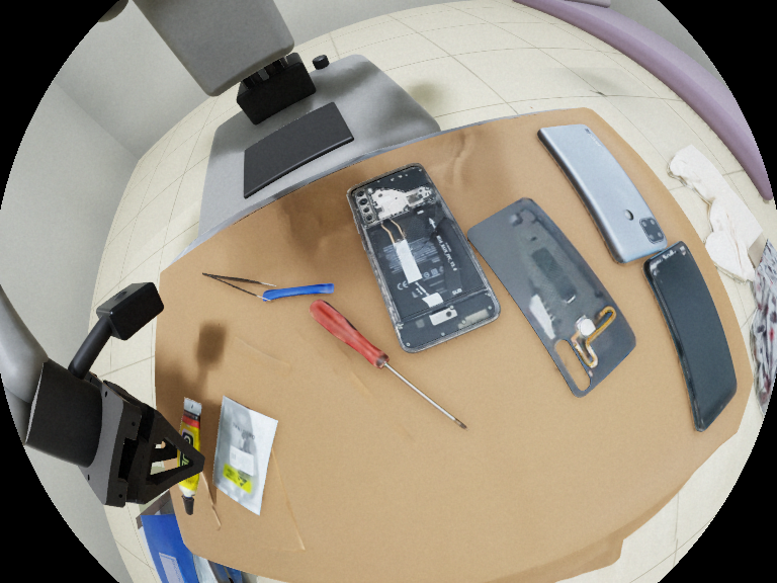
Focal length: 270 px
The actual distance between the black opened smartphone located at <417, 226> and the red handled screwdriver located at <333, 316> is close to 9.5 cm.
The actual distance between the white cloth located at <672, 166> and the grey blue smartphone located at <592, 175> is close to 65.5 cm.
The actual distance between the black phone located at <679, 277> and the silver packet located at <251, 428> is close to 39.4 cm.
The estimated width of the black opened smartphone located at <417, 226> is 7.6 cm.
